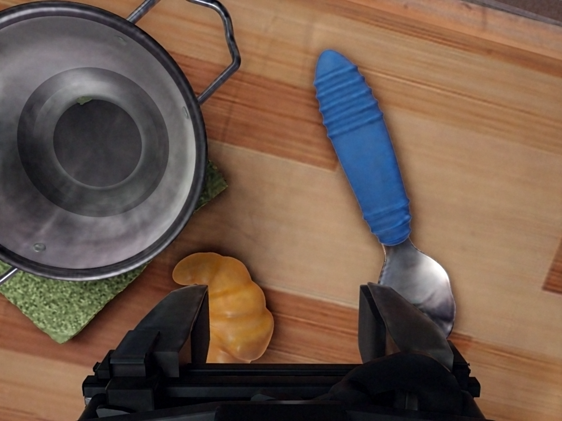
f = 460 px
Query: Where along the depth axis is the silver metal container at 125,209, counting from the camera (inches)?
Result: 7.5
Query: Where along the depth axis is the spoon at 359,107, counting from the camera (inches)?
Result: 7.1
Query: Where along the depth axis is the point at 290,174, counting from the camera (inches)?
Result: 8.0
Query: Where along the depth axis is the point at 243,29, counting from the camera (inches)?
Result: 7.4
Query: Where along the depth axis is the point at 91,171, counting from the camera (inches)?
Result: 7.5
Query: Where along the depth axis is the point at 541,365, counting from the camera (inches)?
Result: 8.9
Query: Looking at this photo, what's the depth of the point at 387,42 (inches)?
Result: 7.5
